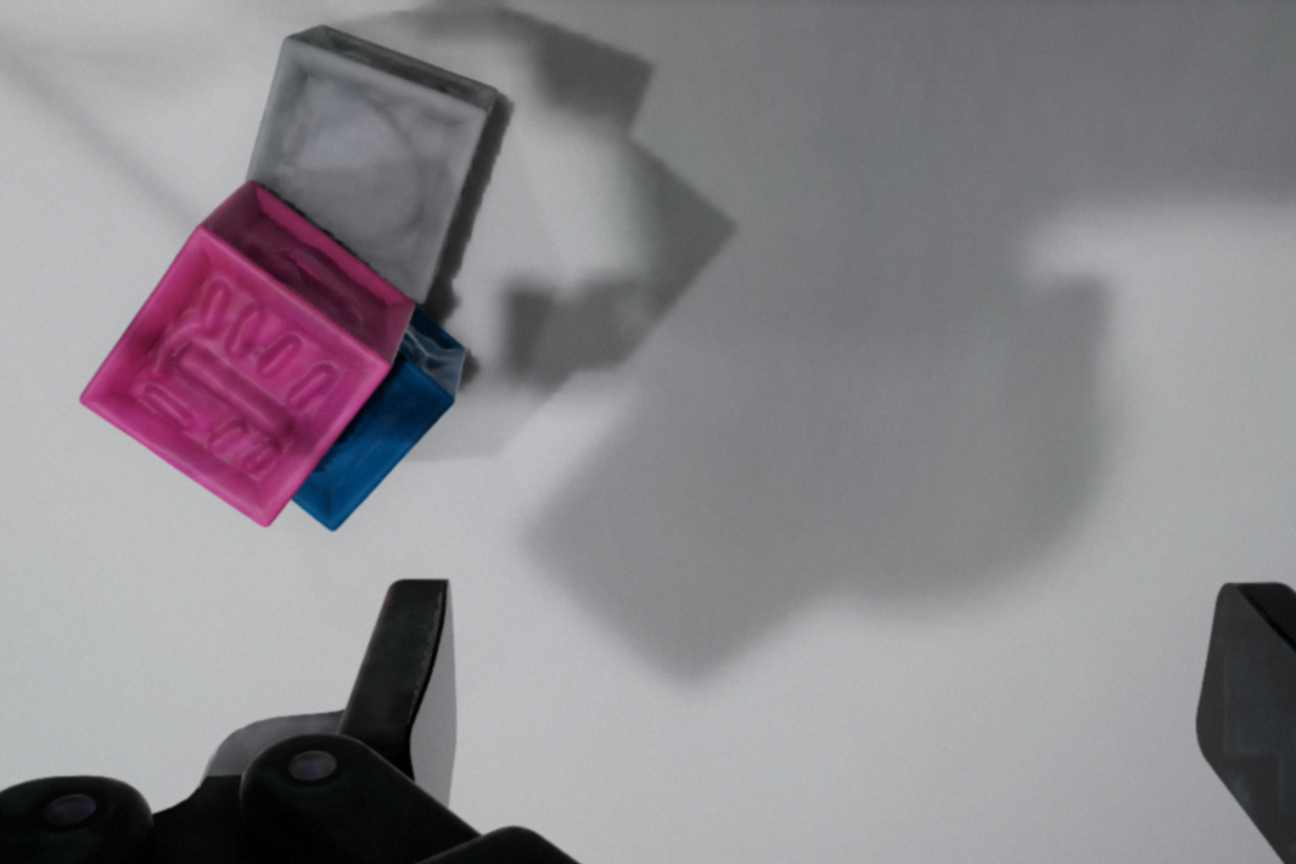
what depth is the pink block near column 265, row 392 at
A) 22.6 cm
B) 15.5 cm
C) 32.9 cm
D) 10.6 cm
C) 32.9 cm
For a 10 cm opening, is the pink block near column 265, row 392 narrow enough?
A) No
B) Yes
B) Yes
